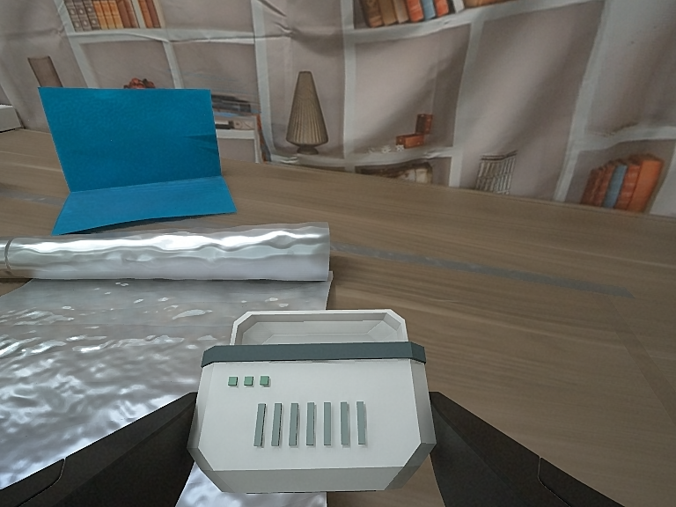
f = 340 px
Which object, point (x=102, y=189) or point (x=279, y=384), has more distance to the camera? -> point (x=102, y=189)
Which object, point (x=40, y=180) or point (x=237, y=315), has more distance to the camera? -> point (x=40, y=180)
Which object, point (x=417, y=212) or point (x=357, y=285), has more distance to the camera? -> point (x=417, y=212)
Which object, the blue folded sheet at (x=172, y=155) or point (x=235, y=166), has more distance to the camera? -> point (x=235, y=166)
